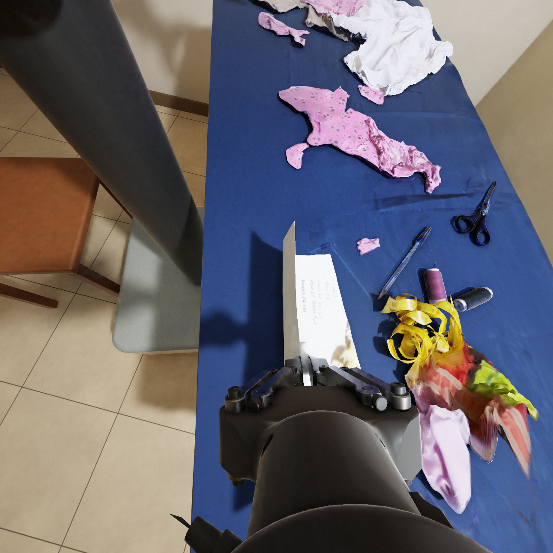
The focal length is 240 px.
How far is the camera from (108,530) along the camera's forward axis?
0.814m

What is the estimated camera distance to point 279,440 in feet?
0.260

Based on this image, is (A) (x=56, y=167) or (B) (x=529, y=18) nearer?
(A) (x=56, y=167)

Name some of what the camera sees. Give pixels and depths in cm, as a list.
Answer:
- pale pink crumpled cloth (436, 468): 26.8 cm
- white crumpled cloth (386, 50): 55.8 cm
- pink spotted cloth (332, 113): 47.8 cm
- yellow measuring tape (426, 310): 31.4 cm
- beige cloth (278, 4): 59.7 cm

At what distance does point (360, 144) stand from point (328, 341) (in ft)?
1.214

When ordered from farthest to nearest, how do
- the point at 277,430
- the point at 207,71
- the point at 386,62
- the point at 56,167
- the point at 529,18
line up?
the point at 207,71
the point at 529,18
the point at 56,167
the point at 386,62
the point at 277,430

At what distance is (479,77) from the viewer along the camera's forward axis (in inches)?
40.69

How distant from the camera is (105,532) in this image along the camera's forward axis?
2.660 feet

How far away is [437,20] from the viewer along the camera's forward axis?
0.910 m

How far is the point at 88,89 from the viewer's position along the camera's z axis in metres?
0.252

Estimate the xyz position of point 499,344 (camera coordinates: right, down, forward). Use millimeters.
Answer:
(323, 98, 345)

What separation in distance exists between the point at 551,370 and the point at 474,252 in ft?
0.626

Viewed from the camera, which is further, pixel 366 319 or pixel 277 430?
pixel 366 319

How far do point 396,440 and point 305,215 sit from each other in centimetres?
34.8

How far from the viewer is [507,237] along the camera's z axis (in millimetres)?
409

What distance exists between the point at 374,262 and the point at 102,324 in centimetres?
115.9

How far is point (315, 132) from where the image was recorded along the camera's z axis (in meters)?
0.451

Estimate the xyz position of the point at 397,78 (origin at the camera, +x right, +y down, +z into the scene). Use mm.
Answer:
(265, -432, 519)
